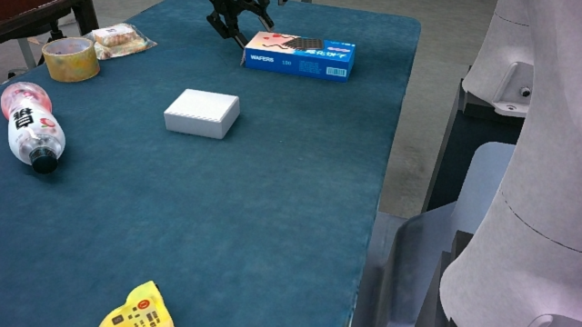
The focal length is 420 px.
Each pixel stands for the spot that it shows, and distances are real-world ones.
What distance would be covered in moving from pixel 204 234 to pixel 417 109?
2.002 metres

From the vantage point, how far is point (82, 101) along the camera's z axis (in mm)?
750

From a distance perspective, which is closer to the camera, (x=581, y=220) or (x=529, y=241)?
(x=581, y=220)

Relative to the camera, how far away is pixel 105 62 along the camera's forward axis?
2.890 ft

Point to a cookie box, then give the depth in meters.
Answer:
(309, 60), 0.832 meters

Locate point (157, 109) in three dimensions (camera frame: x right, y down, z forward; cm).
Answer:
(-23.1, -9.4, 73.6)

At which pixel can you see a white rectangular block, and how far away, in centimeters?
(213, 123), 65.1 centimeters

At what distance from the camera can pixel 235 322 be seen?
0.417 metres

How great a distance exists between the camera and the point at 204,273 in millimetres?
462

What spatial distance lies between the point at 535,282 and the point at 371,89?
0.550 m

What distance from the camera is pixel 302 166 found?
0.620m

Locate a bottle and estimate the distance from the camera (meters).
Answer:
(27, 125), 0.564 meters

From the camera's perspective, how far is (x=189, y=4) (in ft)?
3.929

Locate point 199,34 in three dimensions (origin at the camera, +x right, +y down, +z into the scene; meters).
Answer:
(-0.220, -0.312, 1.023)

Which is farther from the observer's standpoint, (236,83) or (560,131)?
(236,83)

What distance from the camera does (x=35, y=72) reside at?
834mm

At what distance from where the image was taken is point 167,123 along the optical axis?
672mm

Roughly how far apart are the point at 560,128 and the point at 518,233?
0.092 m

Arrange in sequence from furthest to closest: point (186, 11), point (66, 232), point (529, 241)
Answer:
point (186, 11), point (66, 232), point (529, 241)

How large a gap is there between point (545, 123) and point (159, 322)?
0.340m
